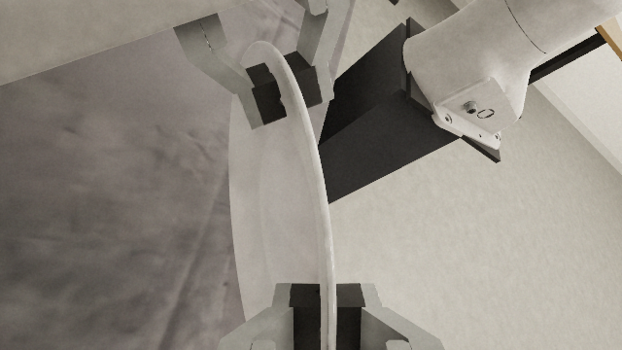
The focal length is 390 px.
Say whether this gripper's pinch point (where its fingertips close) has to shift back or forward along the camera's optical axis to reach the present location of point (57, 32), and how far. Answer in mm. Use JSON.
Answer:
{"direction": "back", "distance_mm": 35}

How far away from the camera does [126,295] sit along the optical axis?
24.6 cm

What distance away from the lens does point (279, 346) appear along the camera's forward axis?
108 mm

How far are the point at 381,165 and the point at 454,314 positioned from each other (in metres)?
1.226

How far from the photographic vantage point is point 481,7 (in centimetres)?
47.6

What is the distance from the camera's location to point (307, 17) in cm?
14.2

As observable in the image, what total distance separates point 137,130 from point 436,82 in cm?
38.8

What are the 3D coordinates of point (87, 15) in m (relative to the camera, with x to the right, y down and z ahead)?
(-0.057, -0.041, 0.099)

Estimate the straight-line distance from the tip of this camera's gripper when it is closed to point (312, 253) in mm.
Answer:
25

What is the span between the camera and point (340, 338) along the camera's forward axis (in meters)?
0.115

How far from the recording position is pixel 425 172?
190.0cm

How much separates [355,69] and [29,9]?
23.64 inches

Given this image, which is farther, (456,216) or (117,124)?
(456,216)

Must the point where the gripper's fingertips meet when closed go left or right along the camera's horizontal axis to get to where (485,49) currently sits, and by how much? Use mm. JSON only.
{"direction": "right", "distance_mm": 210}

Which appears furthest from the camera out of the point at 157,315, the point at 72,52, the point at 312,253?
the point at 157,315

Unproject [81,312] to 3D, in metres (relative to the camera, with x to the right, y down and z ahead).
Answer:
(-0.136, 0.081, 0.229)

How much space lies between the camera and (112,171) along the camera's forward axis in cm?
26.9

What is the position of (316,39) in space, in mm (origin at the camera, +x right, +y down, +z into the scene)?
(2, -47, 135)

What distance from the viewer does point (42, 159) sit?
24.6 centimetres

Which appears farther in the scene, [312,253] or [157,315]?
[157,315]

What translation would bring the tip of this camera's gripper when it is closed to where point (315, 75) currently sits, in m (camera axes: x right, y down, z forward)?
(-0.003, -0.079, 0.007)

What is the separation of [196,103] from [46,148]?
118 mm

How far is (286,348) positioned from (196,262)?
0.610 ft

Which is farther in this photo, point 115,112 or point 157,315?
point 115,112

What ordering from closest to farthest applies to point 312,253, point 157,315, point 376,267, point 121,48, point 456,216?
point 312,253, point 157,315, point 121,48, point 376,267, point 456,216

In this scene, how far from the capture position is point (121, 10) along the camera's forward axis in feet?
0.330

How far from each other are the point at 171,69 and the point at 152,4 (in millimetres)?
244
